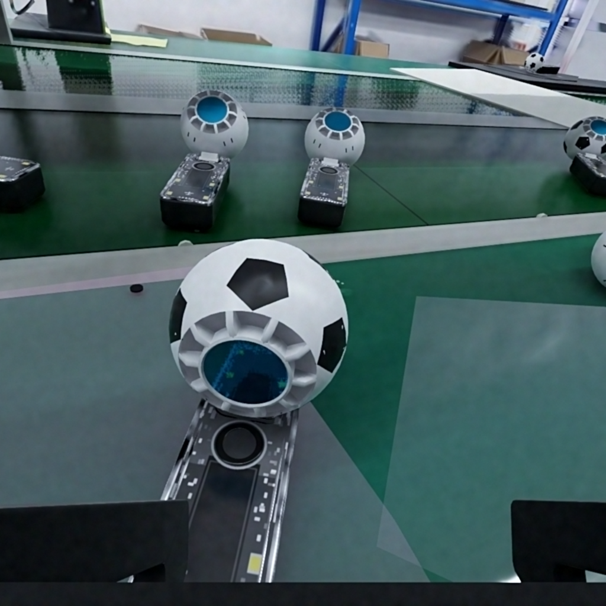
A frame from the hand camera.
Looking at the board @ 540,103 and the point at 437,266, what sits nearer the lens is the point at 437,266.
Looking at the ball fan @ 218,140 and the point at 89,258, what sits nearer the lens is the point at 89,258.
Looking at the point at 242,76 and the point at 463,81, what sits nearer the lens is the point at 242,76.
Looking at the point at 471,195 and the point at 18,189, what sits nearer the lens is the point at 18,189.
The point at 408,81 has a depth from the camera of 1122 mm.
